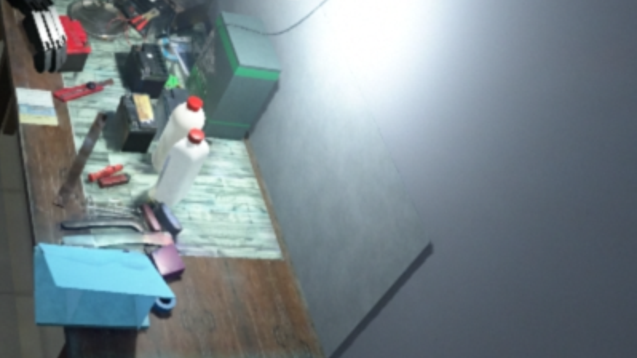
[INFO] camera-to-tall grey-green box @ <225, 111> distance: 2.25 m
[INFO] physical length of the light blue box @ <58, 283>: 0.28 m
